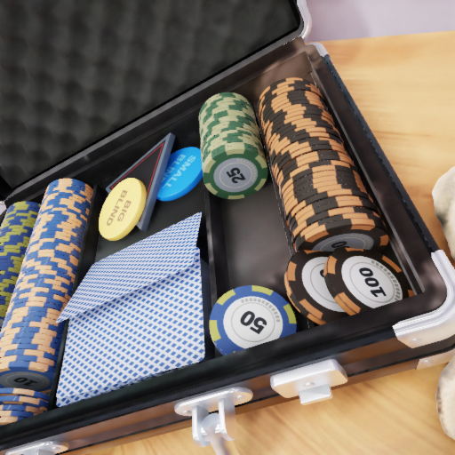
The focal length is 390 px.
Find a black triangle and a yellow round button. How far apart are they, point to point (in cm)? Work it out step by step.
Black triangle: pixel (143, 170), depth ≈ 29.4 cm
Yellow round button: pixel (120, 210), depth ≈ 28.1 cm
Offset across the image ≈ 3.4 cm
Depth offset = 29.4 − 28.1 = 1.3 cm
Distance = √(offset across the image² + depth offset²) = √(3.4² + 1.3²) = 3.6 cm
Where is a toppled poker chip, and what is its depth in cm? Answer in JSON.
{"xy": [318, 310], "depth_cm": 14.9}
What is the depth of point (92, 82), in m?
0.303
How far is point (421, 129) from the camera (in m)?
0.223
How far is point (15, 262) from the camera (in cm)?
28.1
